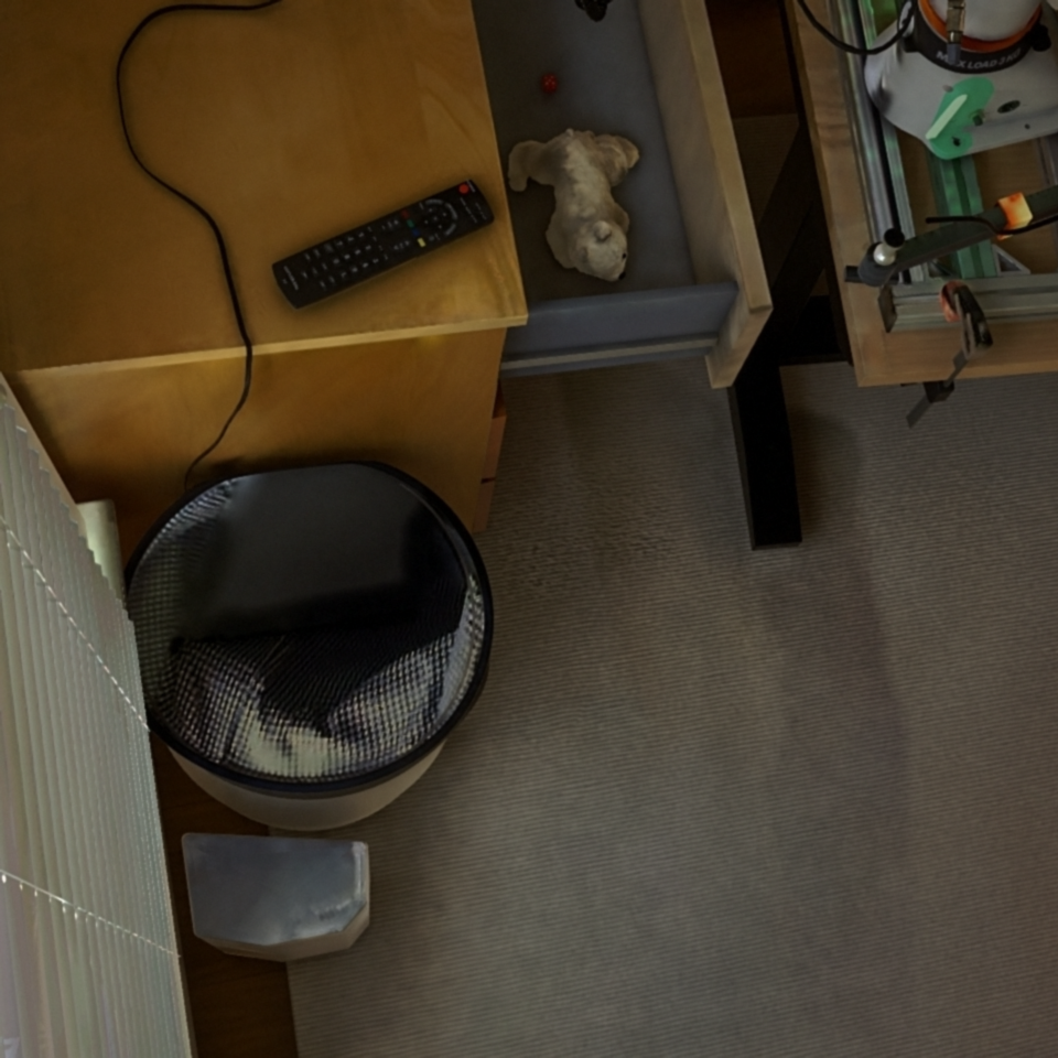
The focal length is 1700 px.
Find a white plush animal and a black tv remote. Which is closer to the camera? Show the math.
White plush animal: pixel (602, 222), depth ≈ 180.8 cm
Black tv remote: pixel (339, 274), depth ≈ 156.3 cm
Depths: 156.3 < 180.8
Answer: black tv remote
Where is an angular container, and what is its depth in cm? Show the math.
Position in the image: (315, 909)
Endpoints: (188, 894), (369, 903)
Size in the image = √((369 − 188)² + (903 − 894)²) = 181 px
Physical size ≈ 19.0 cm
Depth = focal length × physical size ÷ size in the image = 1700 × 19.0 ÷ 181 = 178.5 cm
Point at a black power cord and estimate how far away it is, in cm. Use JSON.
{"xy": [233, 7], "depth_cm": 164.7}
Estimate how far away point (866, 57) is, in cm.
176.6
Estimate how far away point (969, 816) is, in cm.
235.4
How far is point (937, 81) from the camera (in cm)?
167.6
